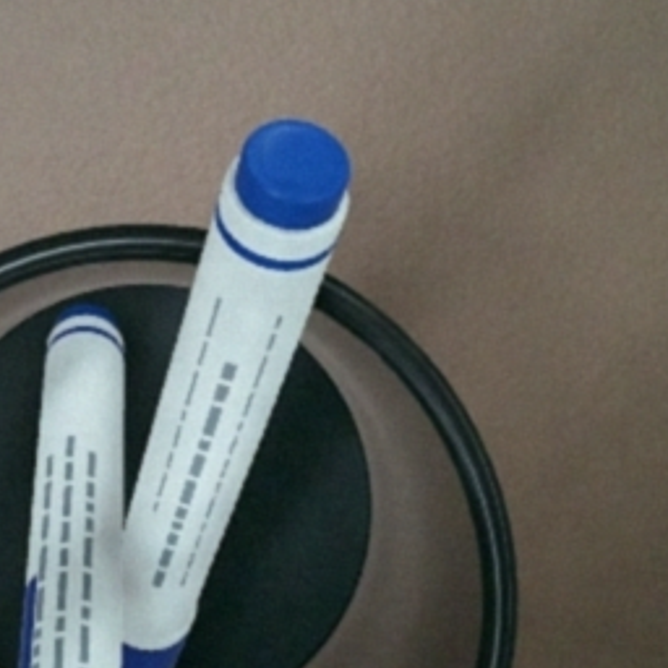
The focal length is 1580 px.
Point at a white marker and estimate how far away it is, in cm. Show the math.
Pixel: (74, 468)
Edge pixels: (26, 583), (122, 583)
Size in the image = 122 − 26 = 96 px
Actual size ≈ 1.4 cm
Distance = focal length × actual size / size in the image = 1580 × 1.4 / 96 = 23.0 cm
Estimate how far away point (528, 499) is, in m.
0.285
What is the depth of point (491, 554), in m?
0.188
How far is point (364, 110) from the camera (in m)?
0.284
